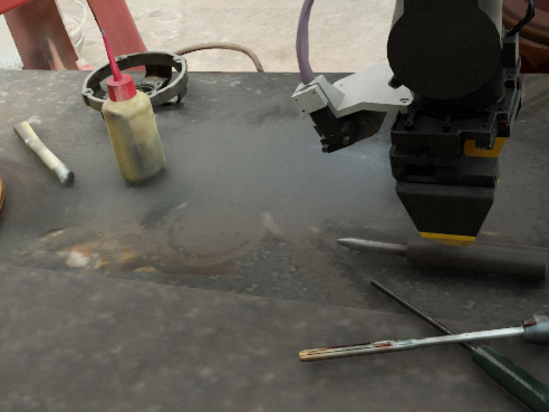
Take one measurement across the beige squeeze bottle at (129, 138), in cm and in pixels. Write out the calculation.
Real size ≈ 4.2 cm
Endpoints: (111, 143), (158, 131)
Apparent size = √((158 − 111)² + (143 − 131)²) = 49 px
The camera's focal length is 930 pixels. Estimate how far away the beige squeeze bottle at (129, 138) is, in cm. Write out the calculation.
Depth = focal length × real size ÷ apparent size = 930 × 4.2 ÷ 49 = 79.7 cm
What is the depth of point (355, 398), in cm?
57.9
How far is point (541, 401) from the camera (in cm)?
53.0
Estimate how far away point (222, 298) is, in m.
0.679
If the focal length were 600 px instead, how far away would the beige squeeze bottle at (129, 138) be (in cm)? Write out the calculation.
Depth = focal length × real size ÷ apparent size = 600 × 4.2 ÷ 49 = 51.4 cm
